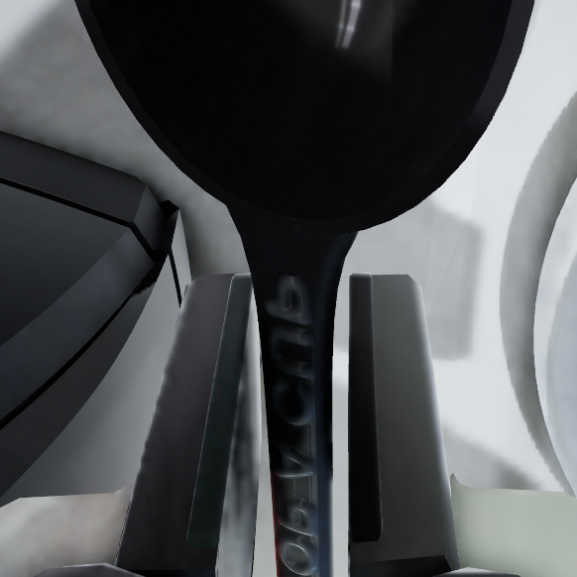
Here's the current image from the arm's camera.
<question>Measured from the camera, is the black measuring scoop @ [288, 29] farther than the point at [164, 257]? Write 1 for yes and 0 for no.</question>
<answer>0</answer>
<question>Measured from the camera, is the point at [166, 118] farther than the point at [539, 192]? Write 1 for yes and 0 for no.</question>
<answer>0</answer>
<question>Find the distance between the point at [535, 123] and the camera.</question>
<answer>162 millimetres</answer>
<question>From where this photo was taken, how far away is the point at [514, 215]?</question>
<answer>171 millimetres</answer>
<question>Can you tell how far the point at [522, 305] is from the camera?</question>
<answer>180 millimetres</answer>
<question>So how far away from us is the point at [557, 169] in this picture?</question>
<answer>164 millimetres</answer>
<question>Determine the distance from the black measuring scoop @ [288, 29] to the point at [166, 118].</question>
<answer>16 millimetres</answer>
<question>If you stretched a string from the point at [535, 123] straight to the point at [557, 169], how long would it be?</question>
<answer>9 millimetres</answer>
